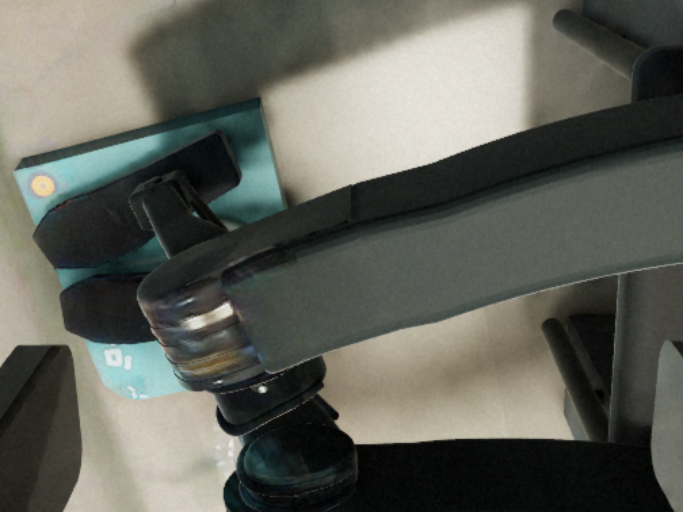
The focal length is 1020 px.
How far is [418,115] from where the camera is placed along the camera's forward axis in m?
1.203

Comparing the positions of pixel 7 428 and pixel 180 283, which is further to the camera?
pixel 180 283

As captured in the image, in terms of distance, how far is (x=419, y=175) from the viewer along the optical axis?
0.738 meters

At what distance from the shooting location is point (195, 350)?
70.9cm

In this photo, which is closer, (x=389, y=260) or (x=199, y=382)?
(x=389, y=260)

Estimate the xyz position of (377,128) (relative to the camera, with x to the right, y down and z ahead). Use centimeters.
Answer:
(4.3, -15.2, 120.8)

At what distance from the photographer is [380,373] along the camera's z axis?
1316 millimetres

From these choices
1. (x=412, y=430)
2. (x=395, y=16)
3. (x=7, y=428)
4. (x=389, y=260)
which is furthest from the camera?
(x=412, y=430)

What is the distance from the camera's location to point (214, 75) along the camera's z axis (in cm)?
118.9

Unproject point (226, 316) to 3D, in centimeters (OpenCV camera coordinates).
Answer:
(-7.9, 4.2, 70.1)

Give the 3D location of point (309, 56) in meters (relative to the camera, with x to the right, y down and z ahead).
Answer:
(-0.037, -0.231, 1.181)

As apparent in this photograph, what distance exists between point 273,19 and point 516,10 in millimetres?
278

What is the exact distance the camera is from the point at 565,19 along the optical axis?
3.627ft

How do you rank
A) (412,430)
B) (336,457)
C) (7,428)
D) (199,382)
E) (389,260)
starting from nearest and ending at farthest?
1. (7,428)
2. (389,260)
3. (199,382)
4. (336,457)
5. (412,430)

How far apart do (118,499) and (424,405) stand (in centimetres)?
43.8

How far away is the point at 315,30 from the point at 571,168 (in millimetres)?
594

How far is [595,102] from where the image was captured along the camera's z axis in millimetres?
1196

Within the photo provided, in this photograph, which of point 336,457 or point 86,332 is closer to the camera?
point 336,457

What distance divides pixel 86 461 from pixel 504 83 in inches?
29.01

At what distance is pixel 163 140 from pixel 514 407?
56.5 cm

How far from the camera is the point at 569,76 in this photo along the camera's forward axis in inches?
46.69

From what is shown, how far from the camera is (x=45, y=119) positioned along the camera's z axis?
3.965ft

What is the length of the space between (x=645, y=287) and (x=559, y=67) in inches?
18.07
